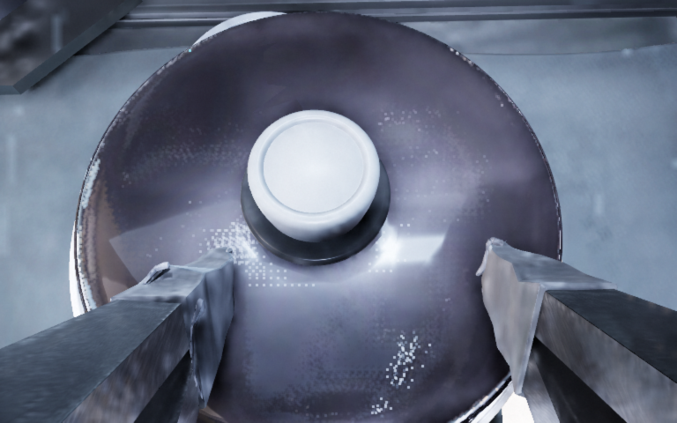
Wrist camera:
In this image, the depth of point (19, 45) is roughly 13 in.
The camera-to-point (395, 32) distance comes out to 6 in.
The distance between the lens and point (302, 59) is 6 in.
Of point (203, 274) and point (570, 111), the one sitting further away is point (570, 111).
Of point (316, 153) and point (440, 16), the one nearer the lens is point (316, 153).
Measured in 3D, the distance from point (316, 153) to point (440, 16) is 11 in.
